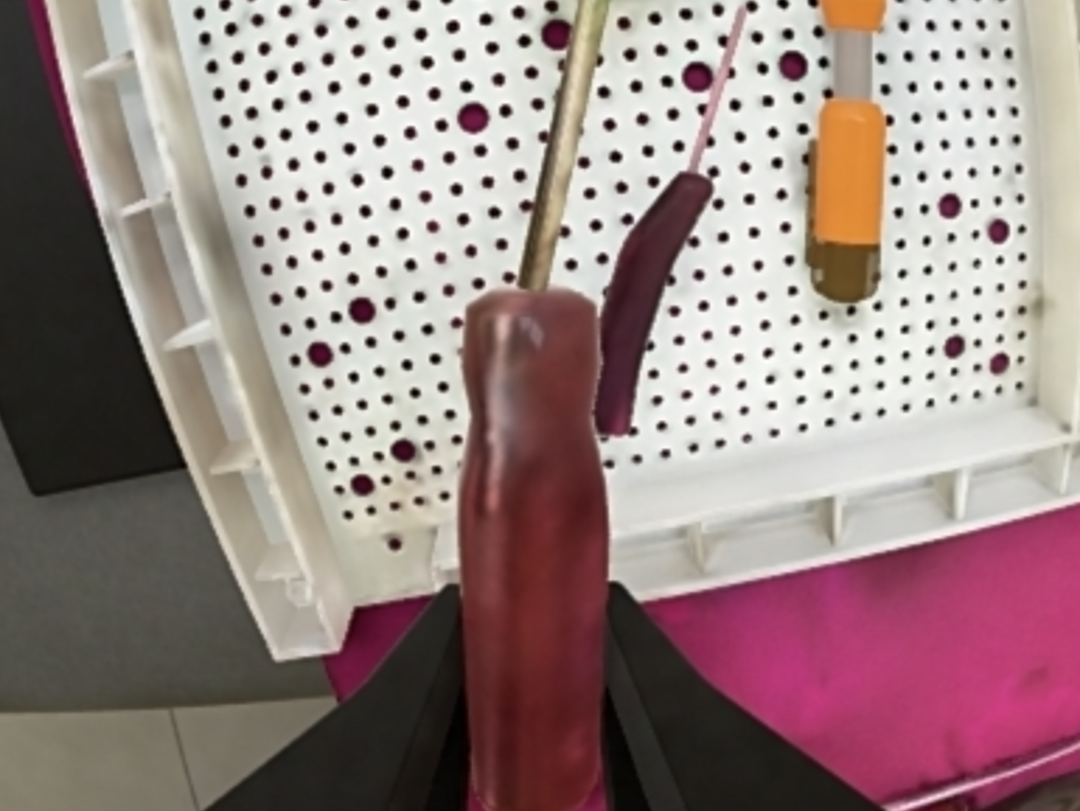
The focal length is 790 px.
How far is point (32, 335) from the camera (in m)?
0.243
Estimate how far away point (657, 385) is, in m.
0.143
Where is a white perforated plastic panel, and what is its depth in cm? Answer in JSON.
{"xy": [1061, 402], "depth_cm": 13.6}
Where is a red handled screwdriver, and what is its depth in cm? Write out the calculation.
Pixel: (551, 489)
Edges: (462, 311), (597, 319)
Size in the image = √((597 − 462)² + (319 − 311)²) = 135 px
Physical size ≈ 1.5 cm
Distance = focal length × physical size / size in the image = 790 × 1.5 / 135 = 8.8 cm
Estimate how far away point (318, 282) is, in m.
0.133
